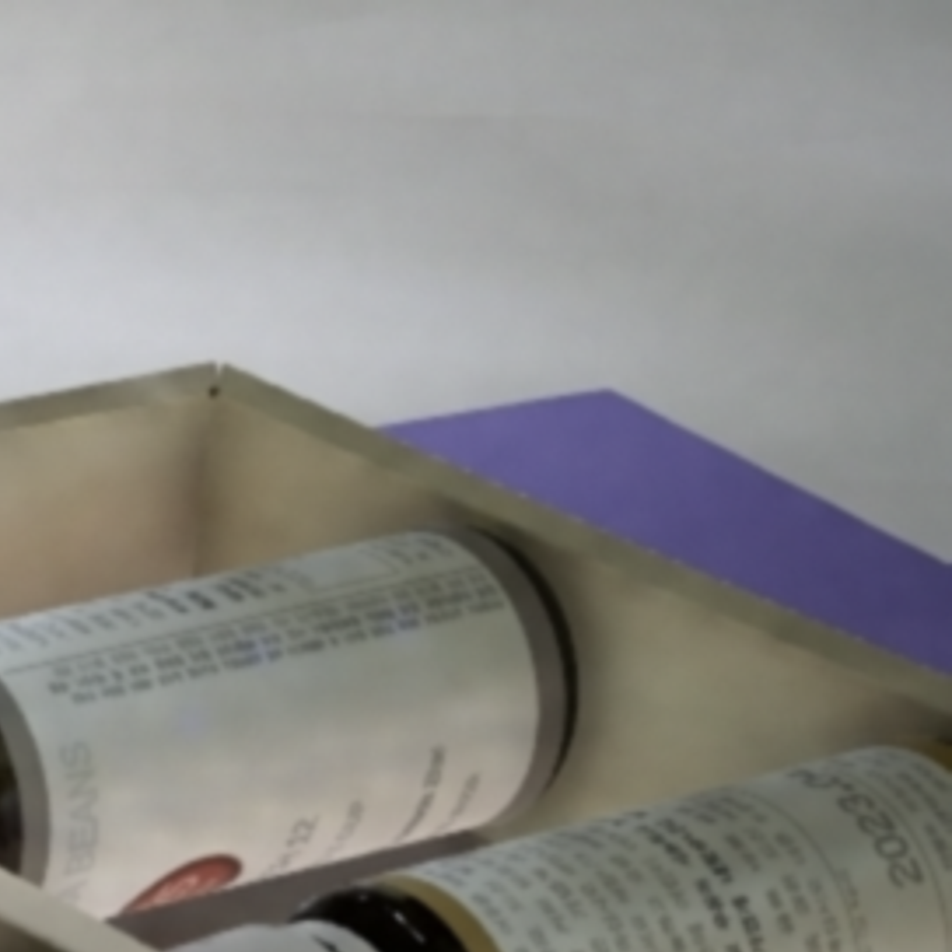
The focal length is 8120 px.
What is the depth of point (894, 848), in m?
0.60
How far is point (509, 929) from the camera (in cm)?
57.5
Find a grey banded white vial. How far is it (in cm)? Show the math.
Pixel: (113, 726)
Edges: (183, 581), (250, 881)
Apparent size = √((250 - 183)² + (881 - 581)²) = 307 px
Physical size ≈ 2.4 cm
Depth = focal length × physical size / apparent size = 8120 × 2.4 / 307 = 63.5 cm
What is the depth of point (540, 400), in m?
0.76
